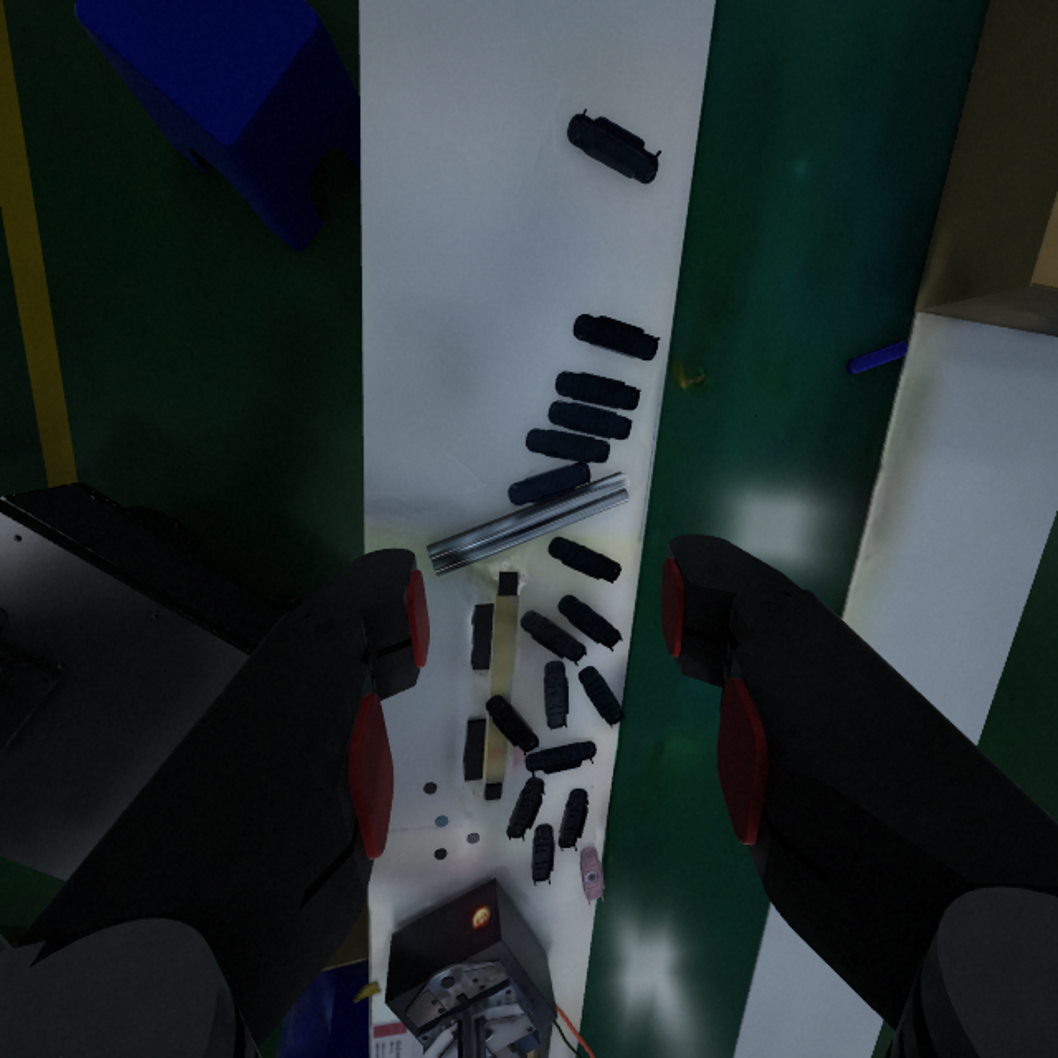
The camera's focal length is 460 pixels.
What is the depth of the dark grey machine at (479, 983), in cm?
54.7
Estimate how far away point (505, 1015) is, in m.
0.525
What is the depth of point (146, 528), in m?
0.819
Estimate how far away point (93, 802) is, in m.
0.753
